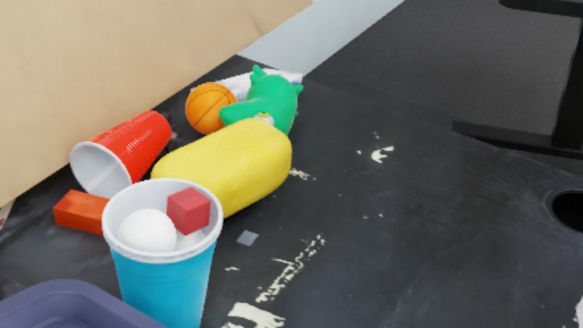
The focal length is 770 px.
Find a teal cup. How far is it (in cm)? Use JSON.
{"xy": [164, 294], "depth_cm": 59.7}
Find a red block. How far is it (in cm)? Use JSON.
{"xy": [193, 218], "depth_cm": 61.3}
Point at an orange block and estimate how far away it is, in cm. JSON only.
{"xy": [86, 212], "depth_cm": 76.1}
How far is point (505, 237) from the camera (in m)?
0.800
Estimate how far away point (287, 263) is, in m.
0.747
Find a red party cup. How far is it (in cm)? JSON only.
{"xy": [114, 172], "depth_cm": 83.0}
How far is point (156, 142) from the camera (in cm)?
82.0
